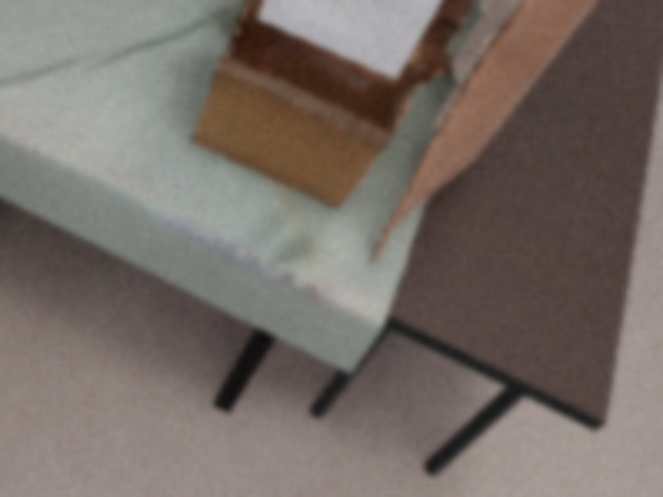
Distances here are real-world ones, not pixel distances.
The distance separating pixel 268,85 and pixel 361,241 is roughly twenty-four centimetres.
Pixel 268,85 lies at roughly one hundred fourteen centimetres from the camera.
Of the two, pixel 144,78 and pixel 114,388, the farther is pixel 114,388.
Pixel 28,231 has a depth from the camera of one hundred seventy-one centimetres.
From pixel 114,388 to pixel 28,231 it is thirty-one centimetres.
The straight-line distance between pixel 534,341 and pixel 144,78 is fifty-eight centimetres.
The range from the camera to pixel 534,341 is one hundred twenty-eight centimetres.
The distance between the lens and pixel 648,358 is two hundred two centimetres.
